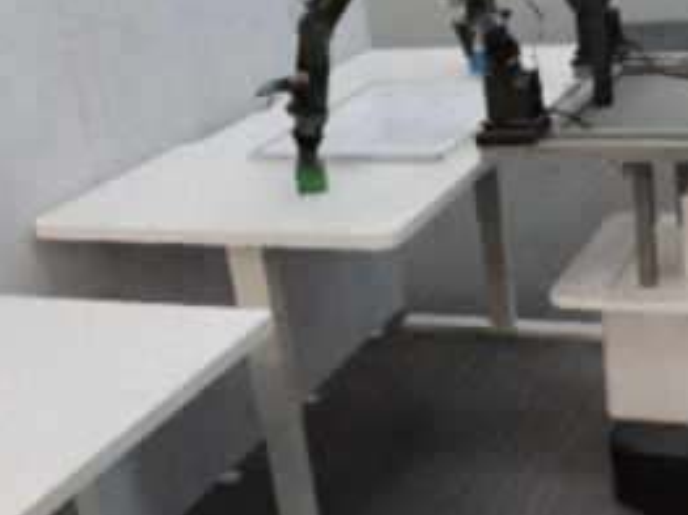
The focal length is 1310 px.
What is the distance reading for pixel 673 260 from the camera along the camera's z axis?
2.531 metres

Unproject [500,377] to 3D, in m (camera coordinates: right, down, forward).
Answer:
(0.392, 0.301, 3.251)

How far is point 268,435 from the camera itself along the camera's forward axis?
245.5 centimetres

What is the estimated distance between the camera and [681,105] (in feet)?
8.019

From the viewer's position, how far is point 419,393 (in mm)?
3234

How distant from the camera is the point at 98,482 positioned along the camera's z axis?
2.564 meters

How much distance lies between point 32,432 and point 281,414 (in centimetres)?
91.0

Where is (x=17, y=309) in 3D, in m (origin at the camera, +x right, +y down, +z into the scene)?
(-0.462, 0.077, 1.946)

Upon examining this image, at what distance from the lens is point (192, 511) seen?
2851mm

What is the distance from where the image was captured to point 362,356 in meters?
3.498

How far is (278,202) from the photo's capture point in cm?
229.4

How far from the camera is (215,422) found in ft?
9.606

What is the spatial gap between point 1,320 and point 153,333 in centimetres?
25.9

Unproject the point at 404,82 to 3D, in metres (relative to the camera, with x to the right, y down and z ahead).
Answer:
(0.140, -0.399, 3.018)
